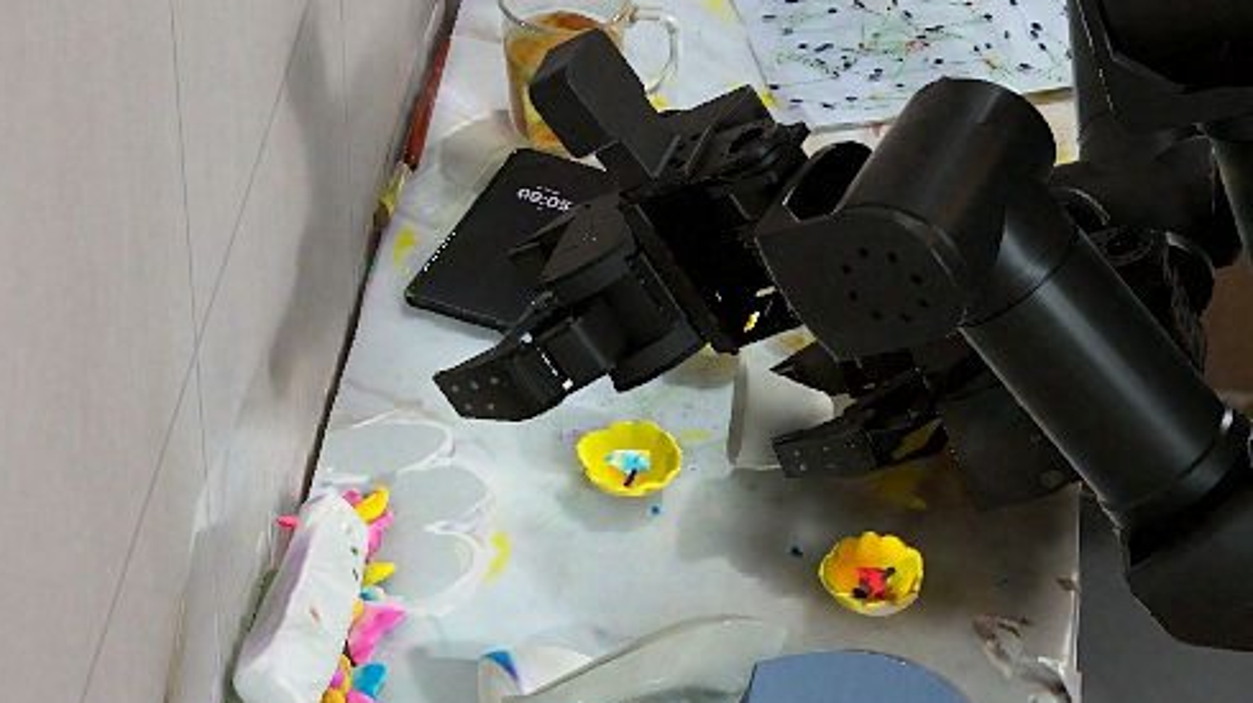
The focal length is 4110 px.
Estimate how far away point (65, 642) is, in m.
1.79
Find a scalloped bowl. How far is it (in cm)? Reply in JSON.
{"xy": [847, 550], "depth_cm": 228.4}
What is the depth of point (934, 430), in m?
2.31
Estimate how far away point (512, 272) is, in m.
2.50
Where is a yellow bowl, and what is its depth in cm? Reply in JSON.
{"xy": [661, 456], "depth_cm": 236.2}
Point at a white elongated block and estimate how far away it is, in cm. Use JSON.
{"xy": [272, 660], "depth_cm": 215.8}
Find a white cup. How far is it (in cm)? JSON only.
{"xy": [786, 412], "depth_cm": 231.6}
